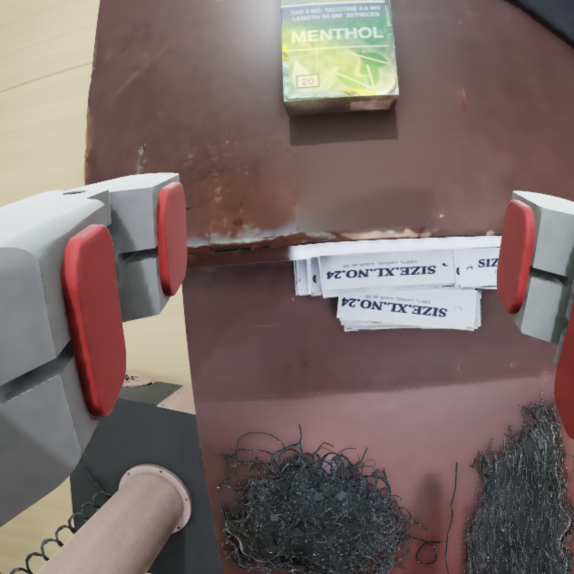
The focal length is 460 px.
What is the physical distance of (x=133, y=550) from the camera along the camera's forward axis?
70.9cm

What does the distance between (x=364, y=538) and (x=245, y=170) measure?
0.364 m

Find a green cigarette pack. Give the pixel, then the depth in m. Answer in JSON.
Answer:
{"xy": [339, 2], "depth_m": 0.219}

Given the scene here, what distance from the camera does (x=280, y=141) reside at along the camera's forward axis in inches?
9.79

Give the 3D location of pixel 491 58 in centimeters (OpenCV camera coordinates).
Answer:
(12.2, -14.2, 23.5)

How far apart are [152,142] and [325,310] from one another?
224 millimetres

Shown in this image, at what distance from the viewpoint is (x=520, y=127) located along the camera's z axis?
23.5cm

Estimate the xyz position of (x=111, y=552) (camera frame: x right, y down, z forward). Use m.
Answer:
(-0.318, 0.456, 0.662)

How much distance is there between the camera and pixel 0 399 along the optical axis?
51mm

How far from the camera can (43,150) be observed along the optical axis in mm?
1276

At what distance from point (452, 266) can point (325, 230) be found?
16.7 cm

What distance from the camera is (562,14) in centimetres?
21.9

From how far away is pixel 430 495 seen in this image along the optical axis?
40.8 cm

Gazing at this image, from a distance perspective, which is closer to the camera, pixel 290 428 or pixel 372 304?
pixel 372 304

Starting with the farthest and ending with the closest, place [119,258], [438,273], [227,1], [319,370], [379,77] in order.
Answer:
[319,370], [438,273], [227,1], [379,77], [119,258]

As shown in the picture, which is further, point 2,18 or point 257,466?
point 2,18

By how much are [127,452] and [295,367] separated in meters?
0.765

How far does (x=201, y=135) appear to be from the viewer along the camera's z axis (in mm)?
253
